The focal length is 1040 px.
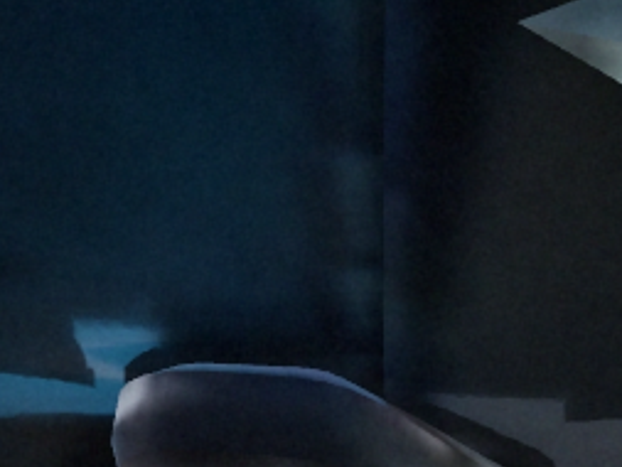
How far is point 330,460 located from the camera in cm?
11.3

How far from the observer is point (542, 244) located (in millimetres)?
94

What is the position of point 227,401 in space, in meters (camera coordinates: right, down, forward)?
(-0.009, 0.019, 0.116)

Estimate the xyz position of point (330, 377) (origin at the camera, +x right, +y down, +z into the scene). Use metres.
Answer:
(0.002, 0.017, 0.121)

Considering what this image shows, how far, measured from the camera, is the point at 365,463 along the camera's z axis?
0.377 feet

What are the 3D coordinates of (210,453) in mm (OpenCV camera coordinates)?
(-11, 25, 115)

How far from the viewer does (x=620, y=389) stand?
12.1cm

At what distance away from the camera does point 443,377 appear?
12.1 cm

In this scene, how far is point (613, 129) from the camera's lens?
0.259 feet

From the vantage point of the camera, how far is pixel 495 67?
0.074 meters

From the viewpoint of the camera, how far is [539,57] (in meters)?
0.073

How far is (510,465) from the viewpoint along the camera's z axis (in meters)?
0.147

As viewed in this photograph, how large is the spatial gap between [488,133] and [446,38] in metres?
0.011
